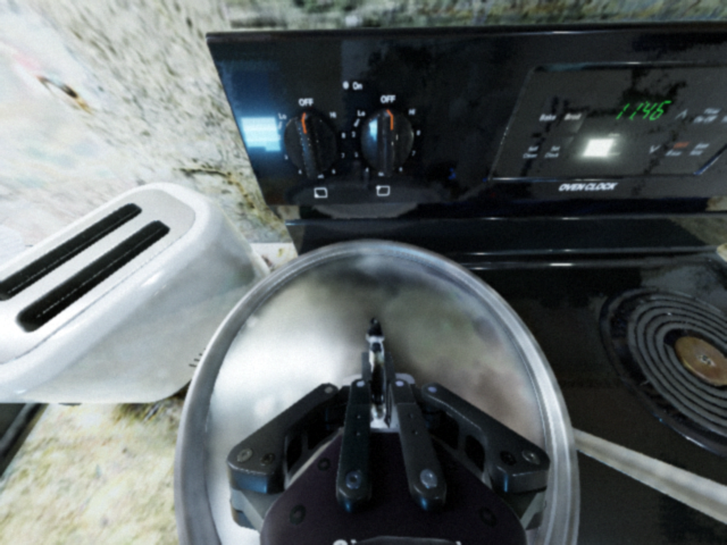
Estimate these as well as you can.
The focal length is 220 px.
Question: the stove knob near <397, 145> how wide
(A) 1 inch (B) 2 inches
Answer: (B) 2 inches

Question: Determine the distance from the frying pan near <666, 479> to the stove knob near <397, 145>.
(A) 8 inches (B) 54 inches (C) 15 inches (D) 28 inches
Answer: (C) 15 inches

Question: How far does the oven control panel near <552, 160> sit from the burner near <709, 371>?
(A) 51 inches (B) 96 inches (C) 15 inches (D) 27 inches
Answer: (C) 15 inches

